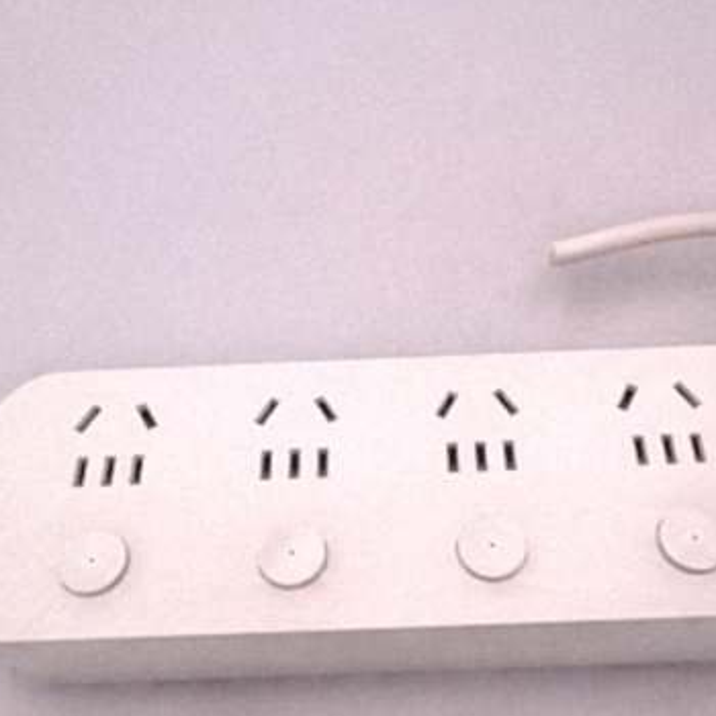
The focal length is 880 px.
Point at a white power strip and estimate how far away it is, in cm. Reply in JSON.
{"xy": [606, 526], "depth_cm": 18.7}
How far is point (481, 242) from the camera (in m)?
0.27
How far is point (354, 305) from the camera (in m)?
0.26
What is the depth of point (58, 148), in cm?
30.5
